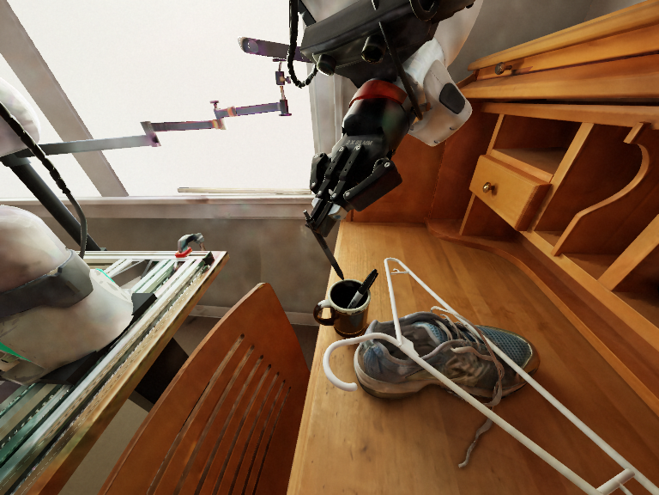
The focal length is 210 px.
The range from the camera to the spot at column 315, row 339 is one hundred seventeen centimetres.
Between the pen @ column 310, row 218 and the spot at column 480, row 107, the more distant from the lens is the spot at column 480, row 107.
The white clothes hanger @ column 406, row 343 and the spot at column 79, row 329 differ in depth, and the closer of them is the white clothes hanger @ column 406, row 343.
